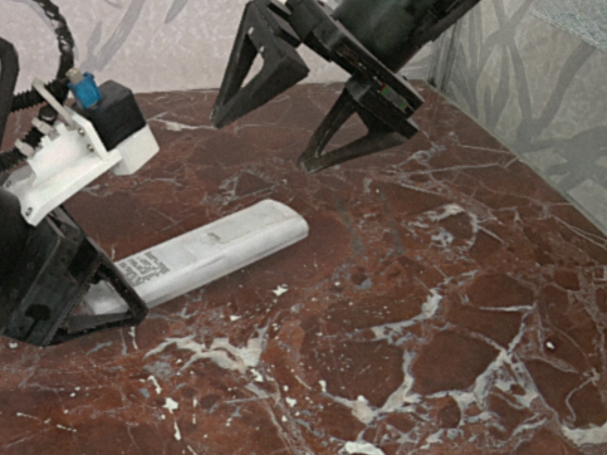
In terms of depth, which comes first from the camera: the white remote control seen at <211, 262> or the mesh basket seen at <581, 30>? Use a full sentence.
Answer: Between the white remote control seen at <211, 262> and the mesh basket seen at <581, 30>, the one that comes first in depth is the white remote control.
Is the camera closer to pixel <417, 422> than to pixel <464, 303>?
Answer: Yes
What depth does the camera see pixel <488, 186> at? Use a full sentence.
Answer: The depth at pixel <488, 186> is 0.640 meters.
